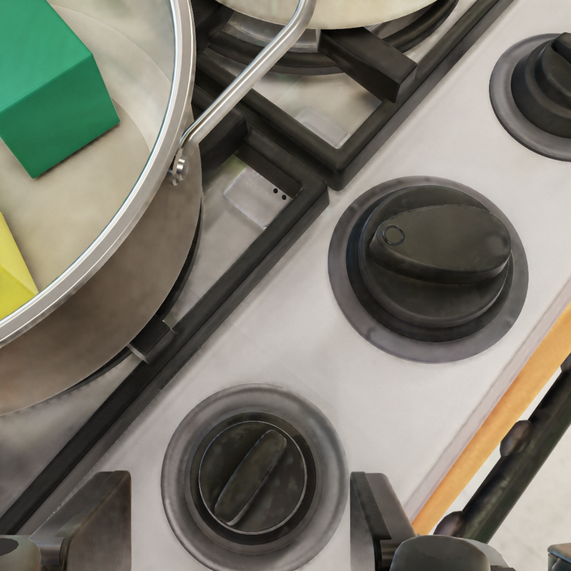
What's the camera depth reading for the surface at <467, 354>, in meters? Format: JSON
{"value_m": 0.182}
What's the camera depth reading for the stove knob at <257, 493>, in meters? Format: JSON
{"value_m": 0.153}
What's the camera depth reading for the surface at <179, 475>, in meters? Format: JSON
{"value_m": 0.170}
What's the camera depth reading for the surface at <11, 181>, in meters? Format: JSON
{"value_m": 0.176}
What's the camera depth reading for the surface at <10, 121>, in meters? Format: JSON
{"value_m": 0.151}
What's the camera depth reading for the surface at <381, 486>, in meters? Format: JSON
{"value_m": 0.115}
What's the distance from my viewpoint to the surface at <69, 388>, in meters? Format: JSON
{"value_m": 0.169}
